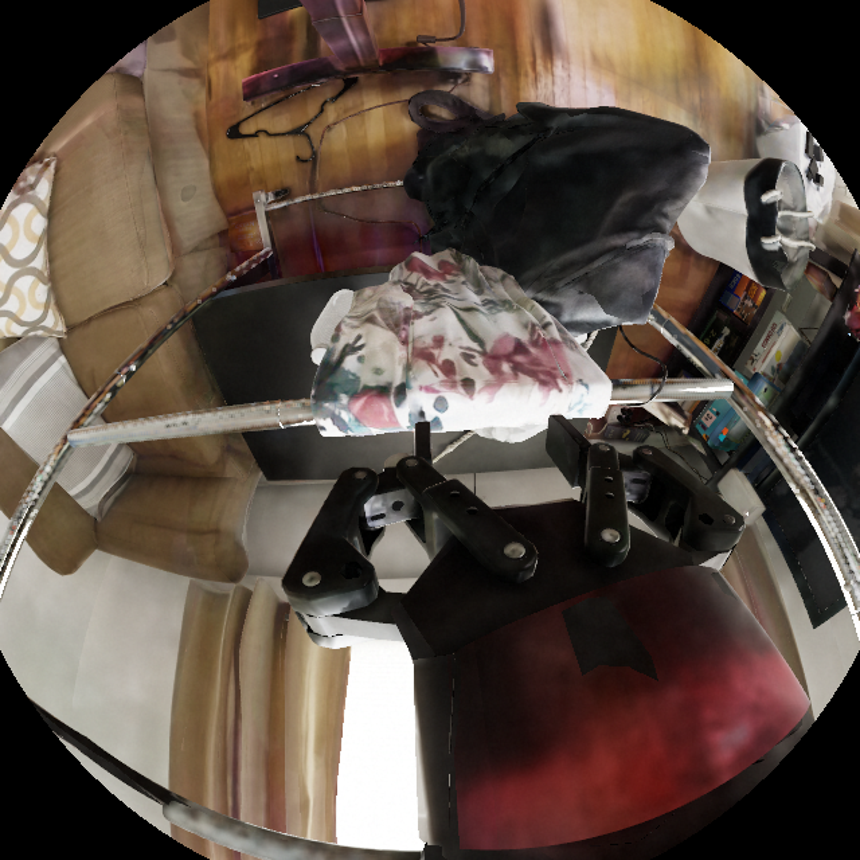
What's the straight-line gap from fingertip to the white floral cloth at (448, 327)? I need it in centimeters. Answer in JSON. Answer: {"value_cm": 9.5}
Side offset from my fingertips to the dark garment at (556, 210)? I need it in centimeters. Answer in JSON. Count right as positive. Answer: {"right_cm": 14.6}
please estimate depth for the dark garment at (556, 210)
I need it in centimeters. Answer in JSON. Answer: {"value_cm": 35.1}
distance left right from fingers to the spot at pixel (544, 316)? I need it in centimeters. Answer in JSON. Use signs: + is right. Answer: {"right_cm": 6.3}
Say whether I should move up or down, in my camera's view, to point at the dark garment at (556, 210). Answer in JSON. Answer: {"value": "up"}
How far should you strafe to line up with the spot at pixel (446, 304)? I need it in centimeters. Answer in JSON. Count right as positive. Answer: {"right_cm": -1.3}
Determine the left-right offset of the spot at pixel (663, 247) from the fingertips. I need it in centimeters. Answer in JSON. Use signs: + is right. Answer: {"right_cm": 18.2}
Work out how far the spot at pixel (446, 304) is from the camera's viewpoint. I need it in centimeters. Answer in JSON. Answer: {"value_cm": 25.4}
